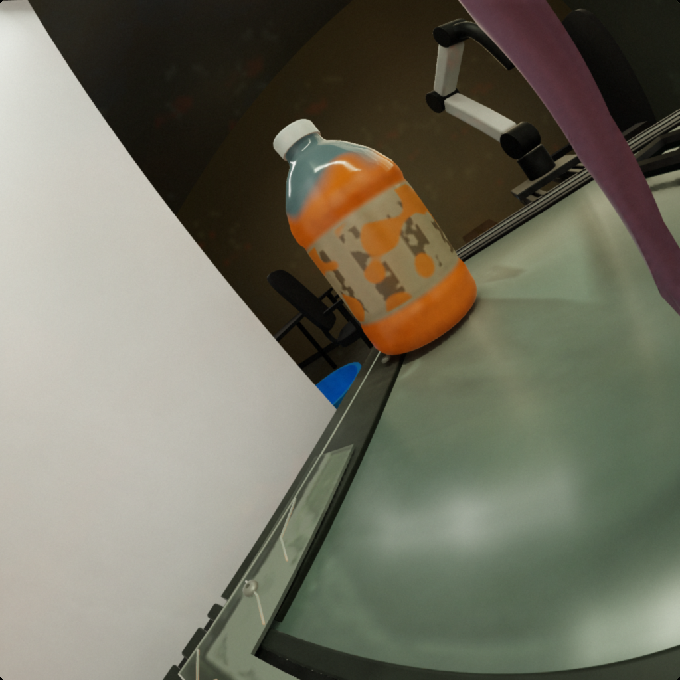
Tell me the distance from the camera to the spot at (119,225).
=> 213 mm.
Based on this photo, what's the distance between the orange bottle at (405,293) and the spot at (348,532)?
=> 171 mm.
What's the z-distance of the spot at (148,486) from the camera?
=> 157 mm.
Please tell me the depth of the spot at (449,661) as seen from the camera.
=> 57 mm.
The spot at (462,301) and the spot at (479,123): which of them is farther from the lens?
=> The spot at (479,123).
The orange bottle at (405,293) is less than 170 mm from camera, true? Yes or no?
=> No.
